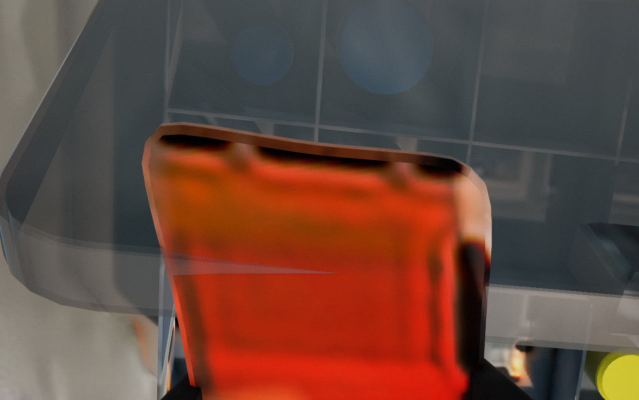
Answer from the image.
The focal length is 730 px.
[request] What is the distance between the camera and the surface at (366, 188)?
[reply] Approx. 9.4 centimeters
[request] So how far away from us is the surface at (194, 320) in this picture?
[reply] Approx. 10.0 centimeters
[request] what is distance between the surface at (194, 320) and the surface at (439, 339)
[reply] Approx. 3.4 centimeters
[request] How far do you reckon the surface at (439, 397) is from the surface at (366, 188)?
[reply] Approx. 3.5 centimeters
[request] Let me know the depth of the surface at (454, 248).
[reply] Approx. 9.8 centimeters
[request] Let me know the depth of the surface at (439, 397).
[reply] Approx. 10.6 centimeters
